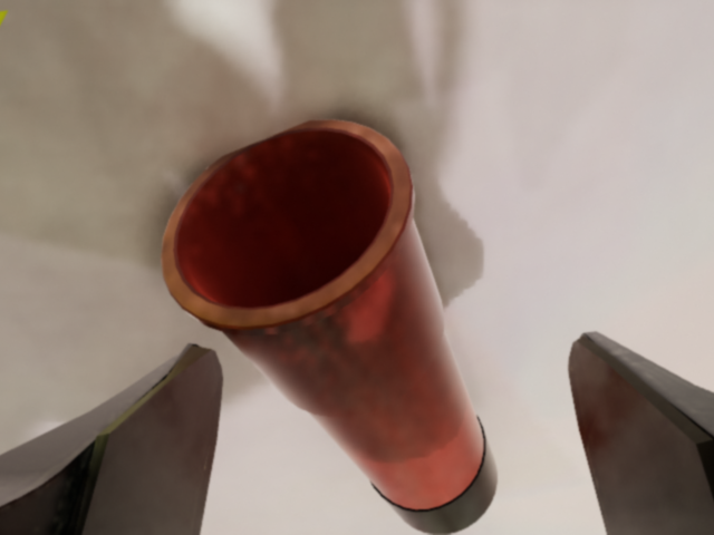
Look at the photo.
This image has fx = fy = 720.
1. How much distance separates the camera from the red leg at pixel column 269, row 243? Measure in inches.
The depth of the red leg at pixel column 269, row 243 is 6.0 inches.
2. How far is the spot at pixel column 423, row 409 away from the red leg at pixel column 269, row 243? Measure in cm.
In the real scene, the spot at pixel column 423, row 409 and the red leg at pixel column 269, row 243 are separated by 4.8 centimetres, point to point.
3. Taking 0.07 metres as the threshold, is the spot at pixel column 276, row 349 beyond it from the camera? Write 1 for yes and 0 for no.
1
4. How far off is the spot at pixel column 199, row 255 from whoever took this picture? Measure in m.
In camera coordinates, the spot at pixel column 199, row 255 has a depth of 0.134 metres.
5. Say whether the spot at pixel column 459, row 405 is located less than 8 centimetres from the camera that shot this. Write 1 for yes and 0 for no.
0
